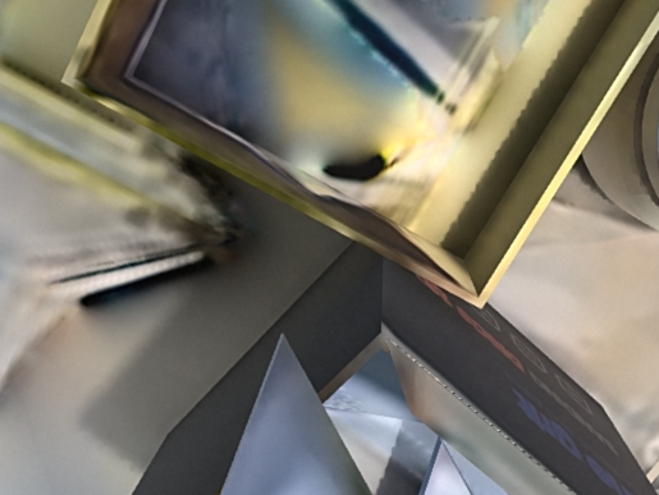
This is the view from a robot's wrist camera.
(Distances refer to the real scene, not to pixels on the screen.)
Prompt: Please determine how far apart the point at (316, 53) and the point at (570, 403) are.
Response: 14.3cm

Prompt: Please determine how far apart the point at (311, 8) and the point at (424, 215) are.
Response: 7.9cm

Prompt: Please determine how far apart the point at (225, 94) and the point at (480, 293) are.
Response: 10.7cm

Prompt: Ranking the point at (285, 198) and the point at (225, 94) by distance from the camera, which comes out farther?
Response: the point at (225, 94)

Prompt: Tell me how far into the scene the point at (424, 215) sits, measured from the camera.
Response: 23.5cm

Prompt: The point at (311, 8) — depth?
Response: 22.1cm

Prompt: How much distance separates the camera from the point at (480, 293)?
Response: 20.0cm

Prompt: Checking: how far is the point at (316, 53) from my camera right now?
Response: 22.4cm

